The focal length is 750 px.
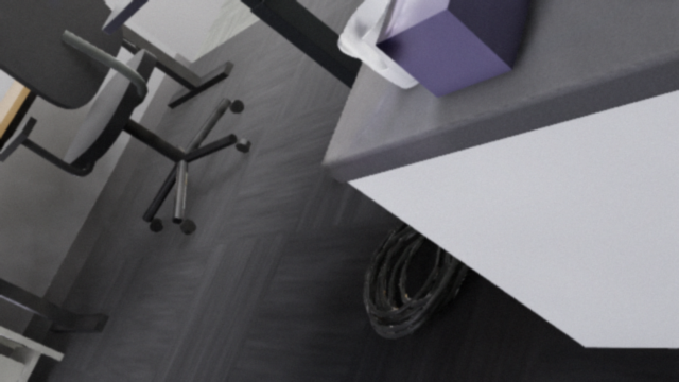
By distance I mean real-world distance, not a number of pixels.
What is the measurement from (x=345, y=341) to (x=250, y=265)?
657 millimetres

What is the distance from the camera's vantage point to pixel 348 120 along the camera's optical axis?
90.1 centimetres

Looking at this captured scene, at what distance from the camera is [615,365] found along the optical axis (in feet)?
3.654

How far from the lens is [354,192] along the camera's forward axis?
200.5 cm

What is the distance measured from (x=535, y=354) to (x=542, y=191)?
1.809ft

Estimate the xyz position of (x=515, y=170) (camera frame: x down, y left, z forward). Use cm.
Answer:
(-2.1, -17.7, 75.7)

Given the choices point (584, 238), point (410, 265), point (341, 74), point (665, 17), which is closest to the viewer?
point (665, 17)

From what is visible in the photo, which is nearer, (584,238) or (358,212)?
(584,238)

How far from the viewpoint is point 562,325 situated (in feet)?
3.549

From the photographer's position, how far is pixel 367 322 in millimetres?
1653

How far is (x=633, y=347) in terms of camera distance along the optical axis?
1.064 meters

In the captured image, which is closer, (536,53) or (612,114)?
(612,114)

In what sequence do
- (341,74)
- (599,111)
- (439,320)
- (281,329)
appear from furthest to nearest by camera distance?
(341,74) → (281,329) → (439,320) → (599,111)

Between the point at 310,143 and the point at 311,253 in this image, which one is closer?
the point at 311,253

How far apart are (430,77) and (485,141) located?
8.3 cm

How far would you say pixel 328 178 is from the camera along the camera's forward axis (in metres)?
2.169

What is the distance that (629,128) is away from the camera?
636mm

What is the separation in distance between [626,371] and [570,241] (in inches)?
14.05

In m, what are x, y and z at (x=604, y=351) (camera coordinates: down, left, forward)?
(0.244, -0.402, 1.142)

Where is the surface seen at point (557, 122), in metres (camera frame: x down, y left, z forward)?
(-0.060, -0.190, 0.656)

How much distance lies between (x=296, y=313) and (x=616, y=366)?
3.123 feet

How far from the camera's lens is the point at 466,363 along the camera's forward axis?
1354 millimetres

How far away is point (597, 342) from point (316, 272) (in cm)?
95.1
